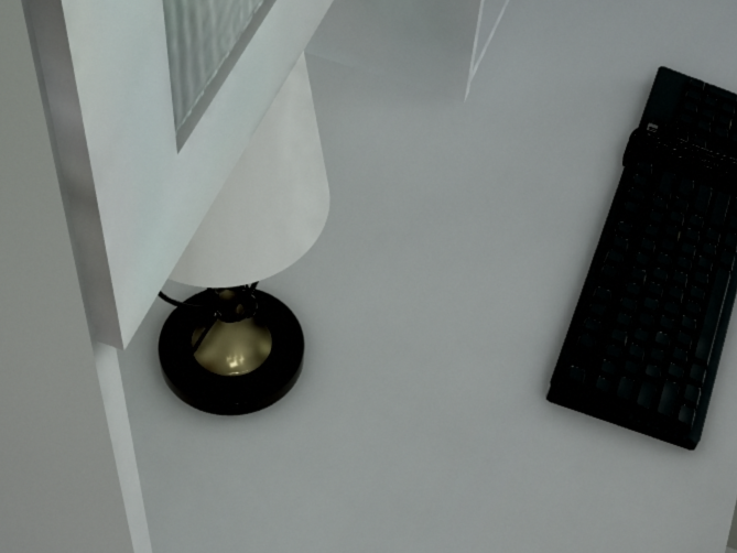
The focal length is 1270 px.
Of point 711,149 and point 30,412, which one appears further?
point 711,149

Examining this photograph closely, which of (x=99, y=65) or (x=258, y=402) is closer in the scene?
(x=99, y=65)

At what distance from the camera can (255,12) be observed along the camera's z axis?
565 millimetres

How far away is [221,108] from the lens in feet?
1.796

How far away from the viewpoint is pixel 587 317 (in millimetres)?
1143

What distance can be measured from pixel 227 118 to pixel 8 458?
0.711ft

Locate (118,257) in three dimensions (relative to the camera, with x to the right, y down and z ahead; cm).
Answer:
(-9.5, -0.7, 48.7)

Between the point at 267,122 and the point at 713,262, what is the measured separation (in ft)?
1.826

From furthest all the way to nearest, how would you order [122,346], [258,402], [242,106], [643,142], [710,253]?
[643,142] → [710,253] → [258,402] → [242,106] → [122,346]

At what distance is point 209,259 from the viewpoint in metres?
0.902

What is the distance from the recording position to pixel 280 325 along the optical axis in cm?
113.2

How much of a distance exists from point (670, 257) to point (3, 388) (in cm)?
76.7

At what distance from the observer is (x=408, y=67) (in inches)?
52.61

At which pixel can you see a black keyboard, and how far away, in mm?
[690,277], 1197 mm

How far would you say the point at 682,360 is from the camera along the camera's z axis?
44.44 inches

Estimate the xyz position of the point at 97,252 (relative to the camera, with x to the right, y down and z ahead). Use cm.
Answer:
(-10.0, -0.9, 47.6)

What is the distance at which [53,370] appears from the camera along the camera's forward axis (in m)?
0.553

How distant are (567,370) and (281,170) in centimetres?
37.2
